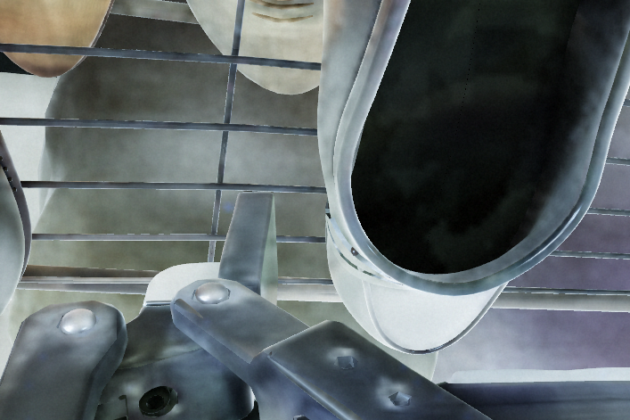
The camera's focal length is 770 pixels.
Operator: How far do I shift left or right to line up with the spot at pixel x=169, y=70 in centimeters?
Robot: Left 15.0 centimetres.
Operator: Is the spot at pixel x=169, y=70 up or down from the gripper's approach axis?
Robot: Down.
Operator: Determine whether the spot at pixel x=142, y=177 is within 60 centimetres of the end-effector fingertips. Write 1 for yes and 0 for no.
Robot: 1
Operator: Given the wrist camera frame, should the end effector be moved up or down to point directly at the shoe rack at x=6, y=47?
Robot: Up.
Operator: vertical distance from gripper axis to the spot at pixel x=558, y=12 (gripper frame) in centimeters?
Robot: Up 2.8 centimetres.
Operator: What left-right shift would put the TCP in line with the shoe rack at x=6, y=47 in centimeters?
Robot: Left 13.7 centimetres.
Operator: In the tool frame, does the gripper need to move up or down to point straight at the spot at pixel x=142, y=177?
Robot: Down.
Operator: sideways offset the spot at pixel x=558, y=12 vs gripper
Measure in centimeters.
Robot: Right 3.8 centimetres.
